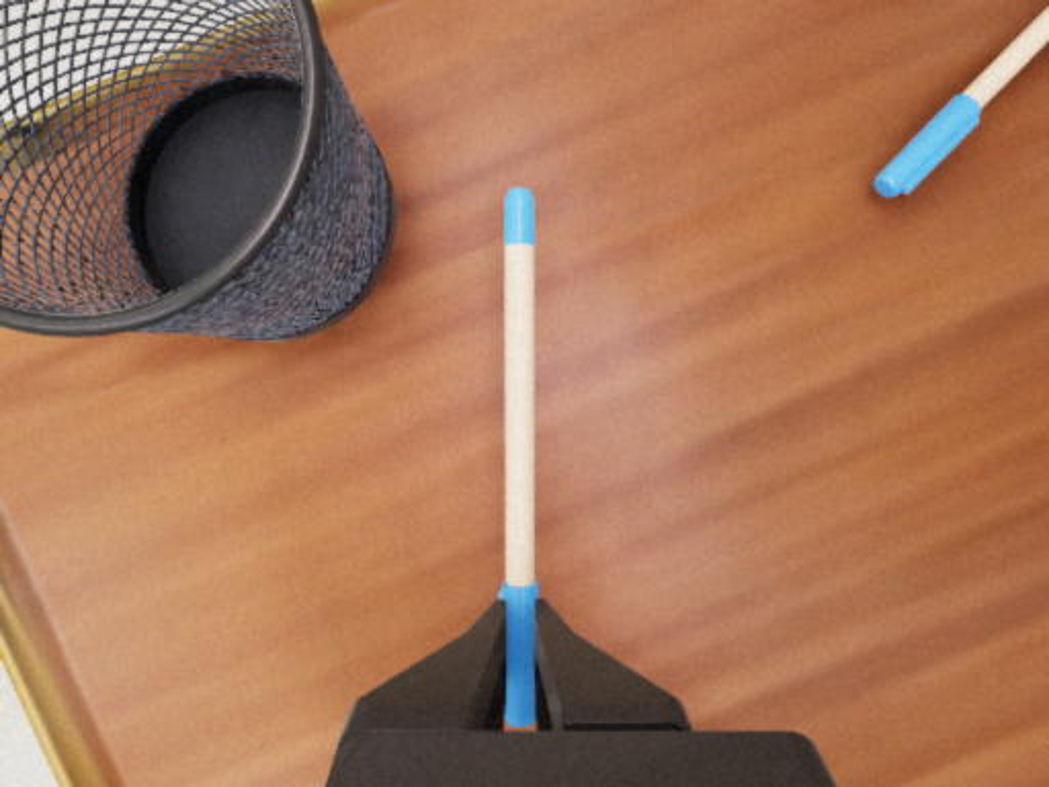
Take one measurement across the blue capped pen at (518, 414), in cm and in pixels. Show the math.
Real span ≈ 13.9 cm
Opposite edges: (518, 188), (518, 727)
Span in the image = 727 - 188 = 539 px
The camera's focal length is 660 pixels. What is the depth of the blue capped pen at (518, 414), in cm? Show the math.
Depth = focal length · real span / span in the image = 660 · 13.9 / 539 = 17.0 cm
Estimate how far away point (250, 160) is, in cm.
21.3
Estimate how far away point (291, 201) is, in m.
0.119
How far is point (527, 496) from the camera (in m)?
0.170
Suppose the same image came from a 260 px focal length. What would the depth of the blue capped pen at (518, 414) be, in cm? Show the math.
Depth = focal length · real span / span in the image = 260 · 13.9 / 539 = 6.7 cm
